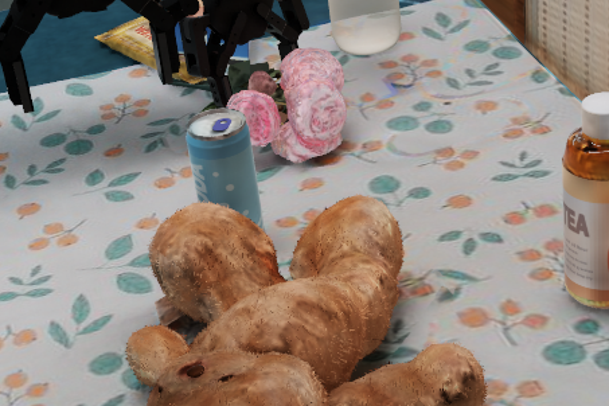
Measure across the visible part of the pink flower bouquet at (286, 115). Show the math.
Real size ≈ 10.3 cm
Opposite edges: (282, 59), (290, 161)
Apparent size = √((290 − 282)² + (161 − 59)²) = 102 px
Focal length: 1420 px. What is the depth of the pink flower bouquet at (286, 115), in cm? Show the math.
Depth = focal length × real size / apparent size = 1420 × 10.3 / 102 = 143.4 cm
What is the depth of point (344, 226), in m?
1.160
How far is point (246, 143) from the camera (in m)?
1.254
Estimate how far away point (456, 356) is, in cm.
104.4
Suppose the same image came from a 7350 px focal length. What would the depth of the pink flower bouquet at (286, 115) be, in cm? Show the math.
Depth = focal length × real size / apparent size = 7350 × 10.3 / 102 = 742.2 cm
